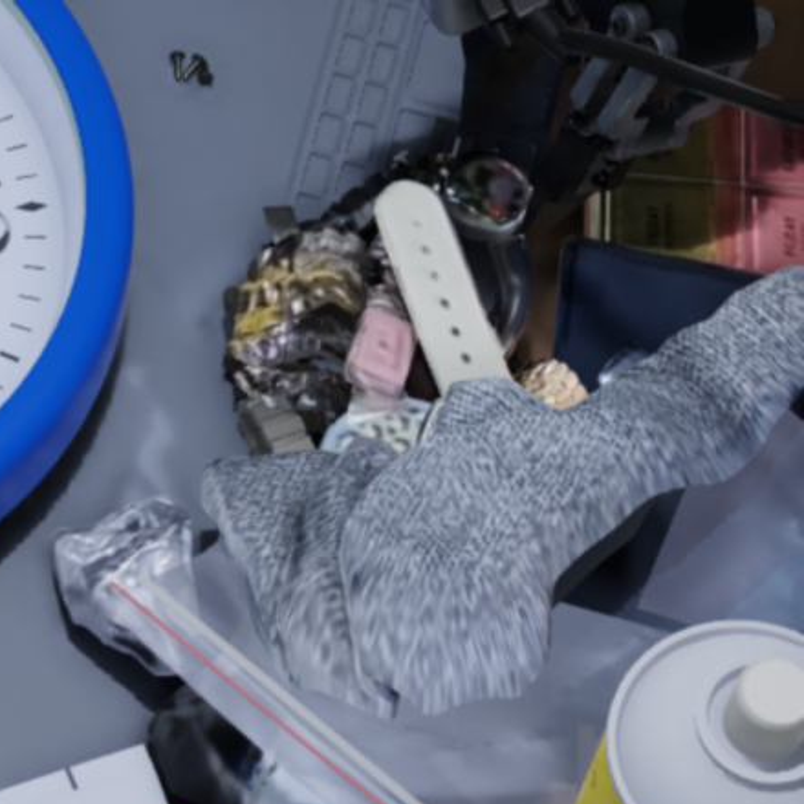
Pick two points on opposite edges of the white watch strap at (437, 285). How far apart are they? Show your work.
Actual size ~ 2.0 cm
Edge pixels: (405, 298), (470, 273)
Size in pixels = sqrt((470 - 405)**2 + (298 - 273)**2) = 70 px
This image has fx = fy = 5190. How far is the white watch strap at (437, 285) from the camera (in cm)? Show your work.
Depth = focal length * actual size / size in pixels = 5190 * 2.0 / 70 = 148.3 cm
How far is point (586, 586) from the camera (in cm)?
139.2
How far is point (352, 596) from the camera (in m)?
1.334
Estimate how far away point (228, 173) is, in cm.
148.8
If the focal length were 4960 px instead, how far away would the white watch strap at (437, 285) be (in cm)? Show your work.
Depth = focal length * actual size / size in pixels = 4960 * 2.0 / 70 = 141.7 cm
